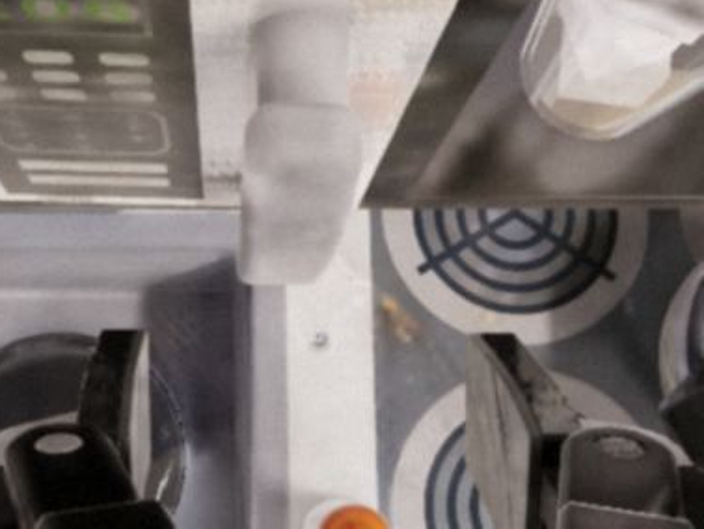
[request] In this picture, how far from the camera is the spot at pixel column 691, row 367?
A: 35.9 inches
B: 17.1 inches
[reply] B
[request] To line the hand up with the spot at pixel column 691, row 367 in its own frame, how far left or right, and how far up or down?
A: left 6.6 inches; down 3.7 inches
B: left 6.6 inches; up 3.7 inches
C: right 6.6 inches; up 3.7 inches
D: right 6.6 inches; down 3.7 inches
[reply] D
